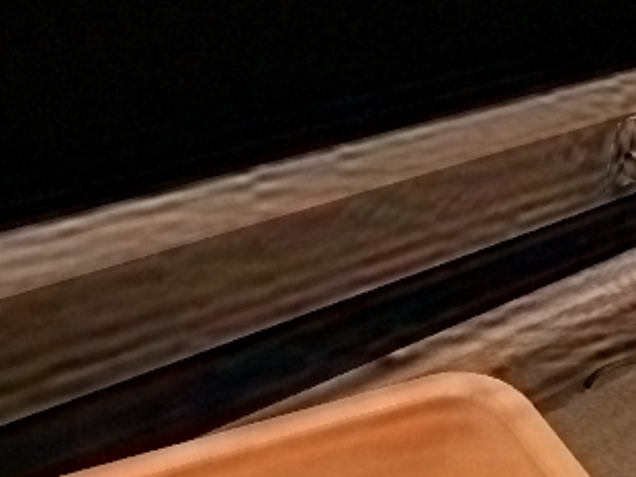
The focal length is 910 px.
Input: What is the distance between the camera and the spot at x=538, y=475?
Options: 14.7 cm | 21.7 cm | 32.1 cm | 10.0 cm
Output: 32.1 cm
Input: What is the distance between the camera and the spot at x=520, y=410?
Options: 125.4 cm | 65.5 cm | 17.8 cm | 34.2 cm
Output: 34.2 cm
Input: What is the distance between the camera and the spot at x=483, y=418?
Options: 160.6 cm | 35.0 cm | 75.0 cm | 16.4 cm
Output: 35.0 cm
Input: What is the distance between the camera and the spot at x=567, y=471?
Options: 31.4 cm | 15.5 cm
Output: 31.4 cm
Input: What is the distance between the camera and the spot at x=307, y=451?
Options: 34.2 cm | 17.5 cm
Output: 34.2 cm
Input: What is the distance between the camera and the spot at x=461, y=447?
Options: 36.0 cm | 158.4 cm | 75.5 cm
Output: 36.0 cm
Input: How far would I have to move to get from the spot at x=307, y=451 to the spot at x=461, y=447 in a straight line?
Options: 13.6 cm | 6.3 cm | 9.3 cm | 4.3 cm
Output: 6.3 cm
